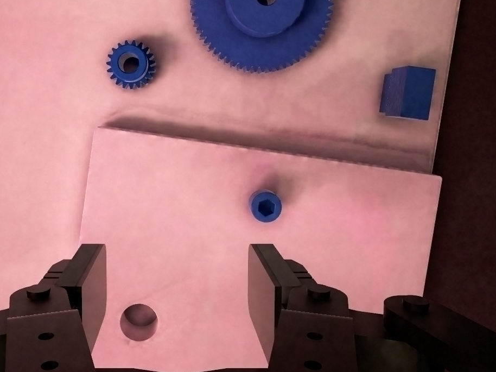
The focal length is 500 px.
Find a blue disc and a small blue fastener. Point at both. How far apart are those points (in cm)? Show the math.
Blue disc: at (227, 10), depth ≈ 21.2 cm
Small blue fastener: at (265, 206), depth ≈ 20.5 cm
Gap in the image plane ≈ 8.3 cm
Depth gap = 21.2 − 20.5 = 0.7 cm
Total distance = √(gap in the image plane² + depth gap²) = √(8.3² + 0.7²) = 8.3 cm
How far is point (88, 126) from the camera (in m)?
0.226
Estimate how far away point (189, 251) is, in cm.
21.4
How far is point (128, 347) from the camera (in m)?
0.215
